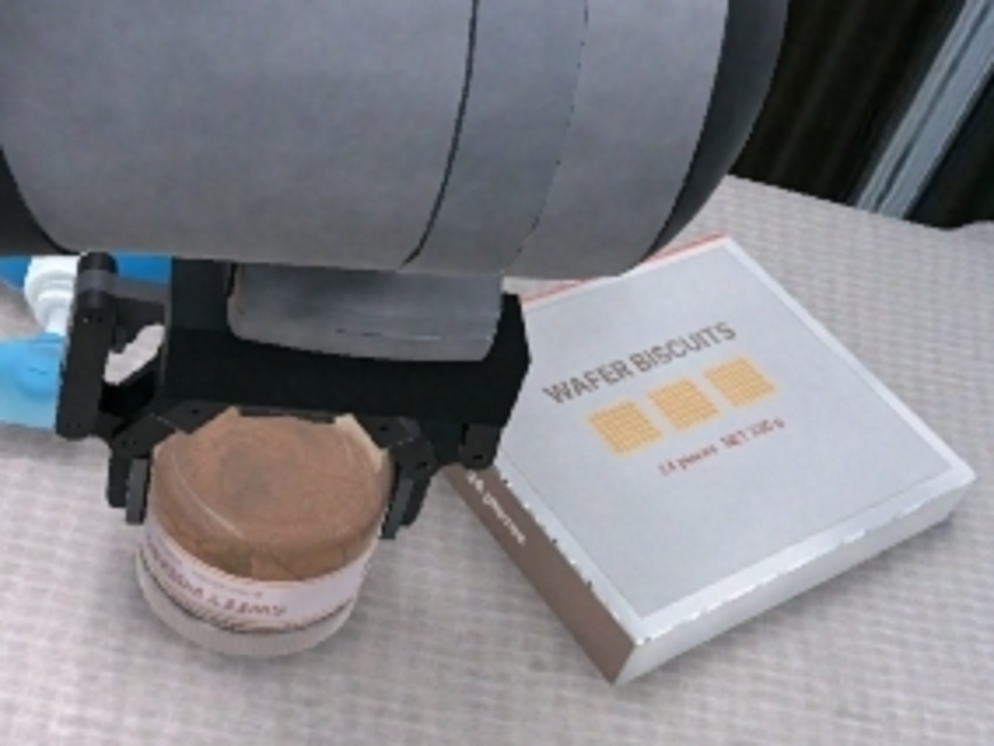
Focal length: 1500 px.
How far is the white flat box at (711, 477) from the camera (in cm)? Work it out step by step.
Physical span ≈ 17.0 cm
Edge pixels: (561, 287), (801, 591)
Apparent span = sqrt((801 - 561)^2 + (591 - 287)^2) = 387 px
Depth = focal length * physical span / apparent span = 1500 * 17.0 / 387 = 65.9 cm
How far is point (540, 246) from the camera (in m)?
0.279
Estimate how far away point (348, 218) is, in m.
0.264
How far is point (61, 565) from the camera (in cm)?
54.2
